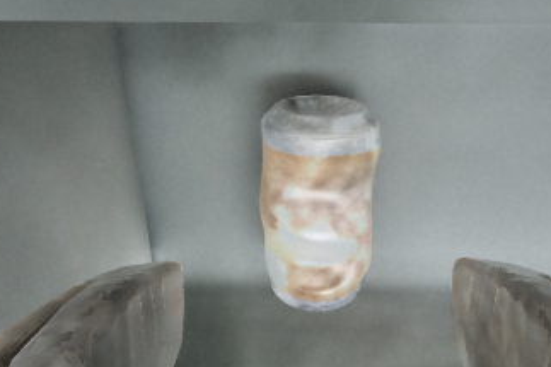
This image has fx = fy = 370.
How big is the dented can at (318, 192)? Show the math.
Real size ≈ 11.9 cm
Edge pixels: (316, 310), (321, 95)
Size in the image = √((321 - 316)² + (310 - 95)²) = 215 px
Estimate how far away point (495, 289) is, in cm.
6.8
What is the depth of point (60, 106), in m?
0.155
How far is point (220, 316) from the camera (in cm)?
27.9
